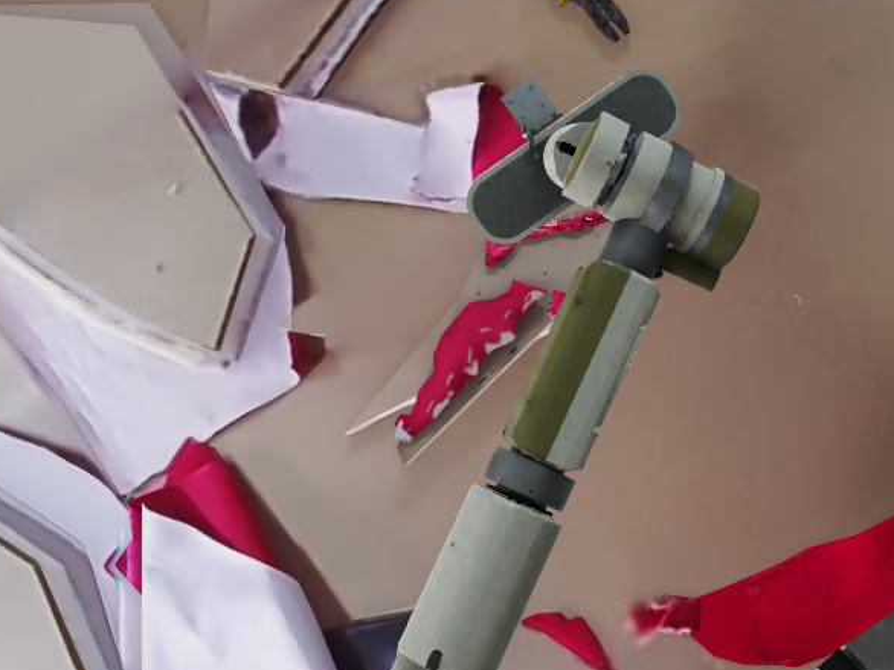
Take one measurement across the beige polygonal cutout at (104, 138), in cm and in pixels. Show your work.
Real size ≈ 20.1 cm
Edges: (27, 245), (158, 65)
Apparent size = √((158 - 27)² + (245 - 65)²) = 223 px
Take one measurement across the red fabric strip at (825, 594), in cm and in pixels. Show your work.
Real size ≈ 8.4 cm
Edges: (805, 549), (846, 642)
Apparent size = √((846 - 805)² + (642 - 549)²) = 102 px
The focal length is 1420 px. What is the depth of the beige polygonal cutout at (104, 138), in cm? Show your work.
Distance from the camera = focal length · real size / apparent size = 1420 · 20.1 / 223 = 128.0 cm
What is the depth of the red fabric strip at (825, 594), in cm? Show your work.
Distance from the camera = focal length · real size / apparent size = 1420 · 8.4 / 102 = 116.9 cm
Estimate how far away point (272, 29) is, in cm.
128.3
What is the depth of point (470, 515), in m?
0.742
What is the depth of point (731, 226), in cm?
75.8
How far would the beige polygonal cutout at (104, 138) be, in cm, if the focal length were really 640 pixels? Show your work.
Distance from the camera = focal length · real size / apparent size = 640 · 20.1 / 223 = 57.7 cm
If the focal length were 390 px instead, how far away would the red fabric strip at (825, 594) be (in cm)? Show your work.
Distance from the camera = focal length · real size / apparent size = 390 · 8.4 / 102 = 32.1 cm
